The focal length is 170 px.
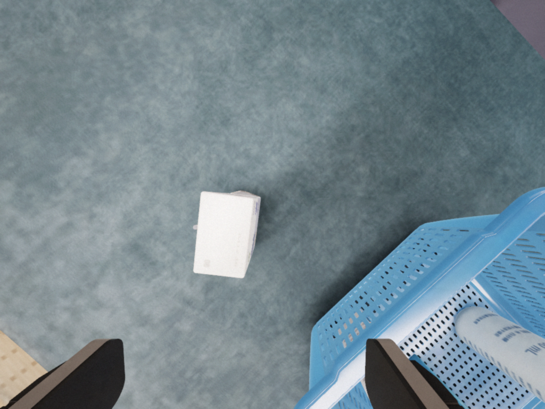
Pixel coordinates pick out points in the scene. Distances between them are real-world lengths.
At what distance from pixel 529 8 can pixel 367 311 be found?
54.1 centimetres

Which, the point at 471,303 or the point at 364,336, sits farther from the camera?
the point at 471,303

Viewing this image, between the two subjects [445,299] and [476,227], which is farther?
[476,227]

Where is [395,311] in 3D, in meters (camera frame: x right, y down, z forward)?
(0.081, 0.071, 0.111)

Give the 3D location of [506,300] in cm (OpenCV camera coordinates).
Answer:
(28.0, 11.4, 20.2)

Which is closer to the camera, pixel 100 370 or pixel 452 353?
pixel 100 370

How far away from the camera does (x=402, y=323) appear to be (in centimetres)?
11.0

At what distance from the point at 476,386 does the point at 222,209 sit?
0.387 meters

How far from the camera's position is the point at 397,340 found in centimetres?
11.0

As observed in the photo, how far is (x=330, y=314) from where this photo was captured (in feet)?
0.649

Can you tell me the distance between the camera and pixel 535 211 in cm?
10.7

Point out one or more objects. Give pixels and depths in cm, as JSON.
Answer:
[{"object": "blue basket", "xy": [420, 296], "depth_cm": 10.9}, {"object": "blue-and-white cylindrical container", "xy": [511, 345], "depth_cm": 16.3}]

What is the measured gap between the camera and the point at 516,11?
0.282 meters

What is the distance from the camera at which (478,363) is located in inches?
8.49

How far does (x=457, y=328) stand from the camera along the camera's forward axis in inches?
8.10

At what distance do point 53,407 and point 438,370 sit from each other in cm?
35.7

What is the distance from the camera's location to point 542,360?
0.146 meters

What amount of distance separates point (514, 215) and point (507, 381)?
0.287 m
